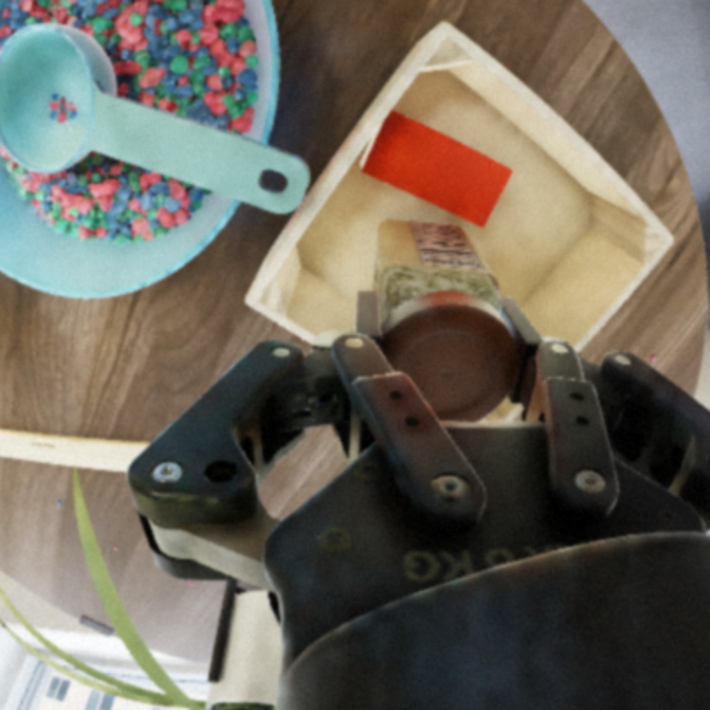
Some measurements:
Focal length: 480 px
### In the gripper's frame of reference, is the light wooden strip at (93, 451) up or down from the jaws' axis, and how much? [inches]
down 5.9 inches

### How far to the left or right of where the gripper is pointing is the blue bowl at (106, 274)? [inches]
left 5.3 inches

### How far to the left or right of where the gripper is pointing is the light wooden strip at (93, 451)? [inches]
left 8.5 inches

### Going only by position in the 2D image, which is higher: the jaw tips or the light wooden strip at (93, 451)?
the jaw tips

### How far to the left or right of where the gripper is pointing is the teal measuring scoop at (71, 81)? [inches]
left 6.0 inches

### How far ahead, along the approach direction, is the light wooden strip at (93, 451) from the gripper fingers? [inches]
2.9 inches

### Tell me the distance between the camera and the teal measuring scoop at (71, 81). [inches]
6.7 inches

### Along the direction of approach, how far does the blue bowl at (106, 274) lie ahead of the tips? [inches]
0.8 inches

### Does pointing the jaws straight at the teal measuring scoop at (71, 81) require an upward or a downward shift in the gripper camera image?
up

